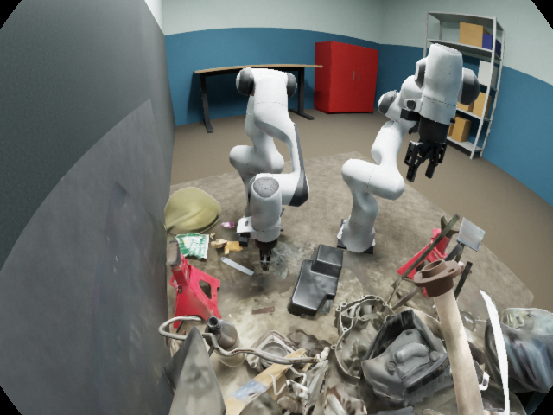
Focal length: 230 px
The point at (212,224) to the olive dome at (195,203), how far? 137 mm
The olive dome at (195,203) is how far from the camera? 1070 mm
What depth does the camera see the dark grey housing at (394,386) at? 321 mm
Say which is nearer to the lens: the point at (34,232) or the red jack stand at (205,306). The point at (34,232)
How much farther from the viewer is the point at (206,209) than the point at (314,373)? 722 mm
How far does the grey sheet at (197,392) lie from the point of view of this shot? 237 mm
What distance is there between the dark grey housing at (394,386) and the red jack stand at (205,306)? 590 mm
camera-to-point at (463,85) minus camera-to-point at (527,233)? -578 mm
